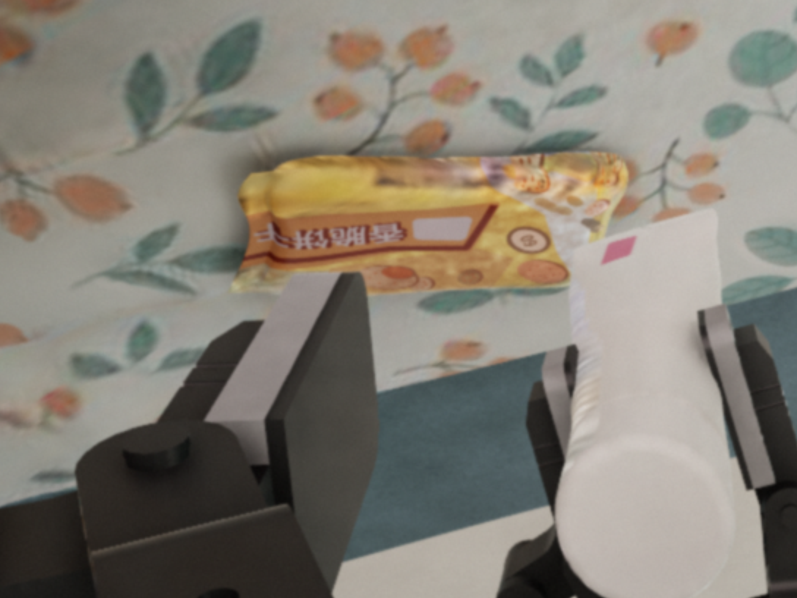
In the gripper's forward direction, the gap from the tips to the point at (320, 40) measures 38.3 centimeters.
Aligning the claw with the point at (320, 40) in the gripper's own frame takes 10.9 centimeters left and 4.6 centimeters down.
